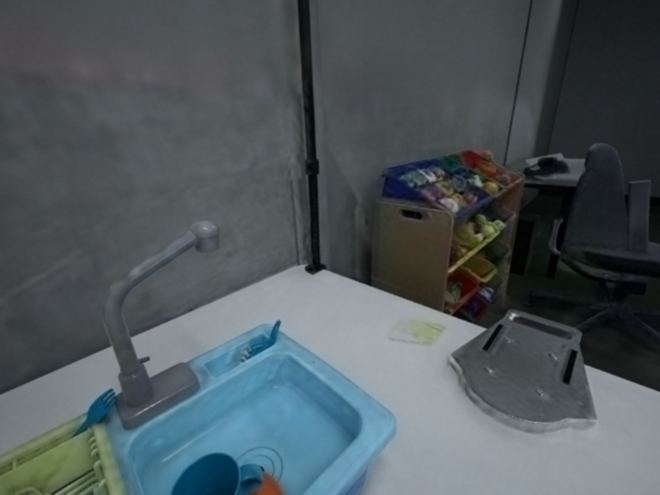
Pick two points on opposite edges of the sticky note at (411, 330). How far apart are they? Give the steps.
Actual size ≈ 8.4 cm
Opposite edges: (395, 328), (438, 334)
Apparent size = √((438 − 395)² + (334 − 328)²) = 43 px
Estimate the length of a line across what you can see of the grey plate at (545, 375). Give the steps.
Actual size ≈ 19.6 cm
Opposite edges: (459, 376), (585, 368)
Apparent size = √((585 − 459)² + (376 − 368)²) = 126 px
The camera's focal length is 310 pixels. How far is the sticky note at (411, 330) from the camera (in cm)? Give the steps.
Depth = focal length × actual size / apparent size = 310 × 8.4 / 43 = 60.6 cm
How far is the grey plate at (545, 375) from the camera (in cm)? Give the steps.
Depth = focal length × actual size / apparent size = 310 × 19.6 / 126 = 48.2 cm
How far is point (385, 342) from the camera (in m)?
0.59
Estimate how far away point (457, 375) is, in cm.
50.6
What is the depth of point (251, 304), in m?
0.74
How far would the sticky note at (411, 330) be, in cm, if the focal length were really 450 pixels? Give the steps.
Depth = focal length × actual size / apparent size = 450 × 8.4 / 43 = 87.9 cm
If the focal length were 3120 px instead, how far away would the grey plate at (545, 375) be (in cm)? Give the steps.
Depth = focal length × actual size / apparent size = 3120 × 19.6 / 126 = 485.3 cm
